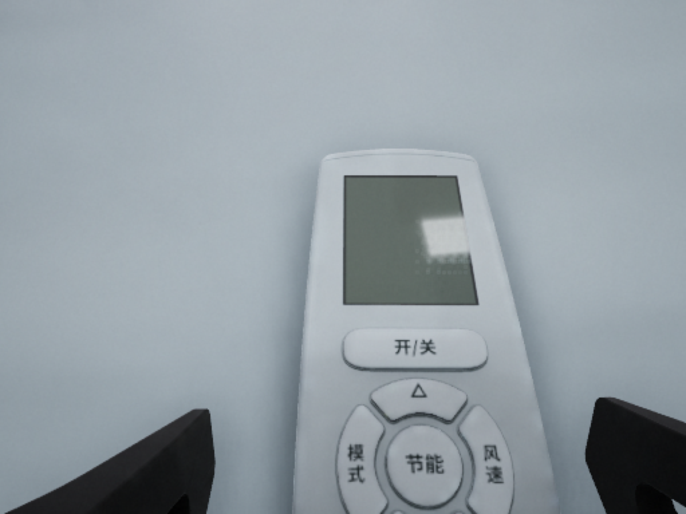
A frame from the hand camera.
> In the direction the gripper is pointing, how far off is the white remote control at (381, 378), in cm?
1.5 cm.
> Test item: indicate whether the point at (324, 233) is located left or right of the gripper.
Left.
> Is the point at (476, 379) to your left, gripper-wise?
No.
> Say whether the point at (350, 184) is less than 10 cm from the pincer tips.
Yes.
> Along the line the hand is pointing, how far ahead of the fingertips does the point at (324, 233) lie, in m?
0.046 m.
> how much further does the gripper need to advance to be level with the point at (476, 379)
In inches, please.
0.6 in.
